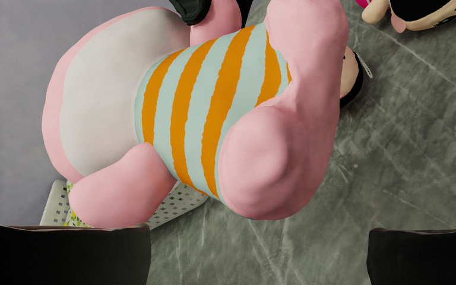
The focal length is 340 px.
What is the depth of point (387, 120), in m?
0.412
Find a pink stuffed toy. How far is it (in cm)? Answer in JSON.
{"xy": [196, 132], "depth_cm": 13.7}
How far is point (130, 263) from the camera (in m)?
0.076
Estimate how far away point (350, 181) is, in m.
0.398
